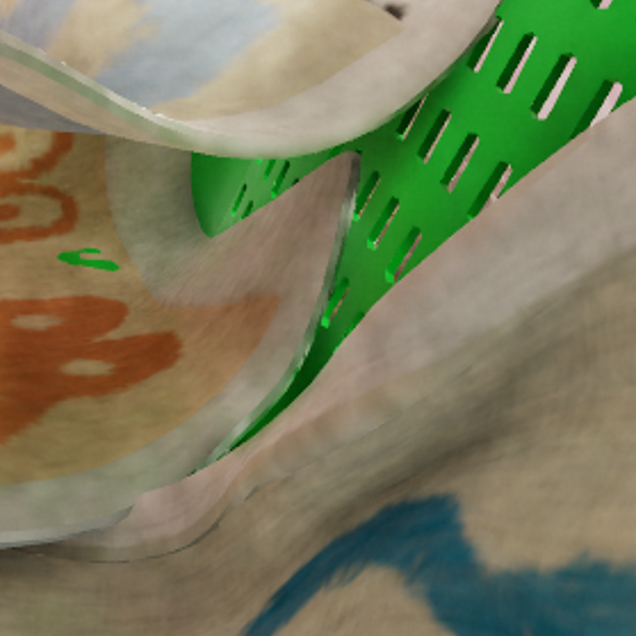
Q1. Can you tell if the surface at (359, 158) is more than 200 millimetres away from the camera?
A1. nope

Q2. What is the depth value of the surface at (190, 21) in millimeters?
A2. 78

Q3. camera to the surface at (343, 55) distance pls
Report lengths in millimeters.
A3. 77

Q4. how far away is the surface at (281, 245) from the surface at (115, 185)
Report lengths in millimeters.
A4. 66

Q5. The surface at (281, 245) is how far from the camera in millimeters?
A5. 96

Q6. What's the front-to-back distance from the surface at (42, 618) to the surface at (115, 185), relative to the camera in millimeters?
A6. 90

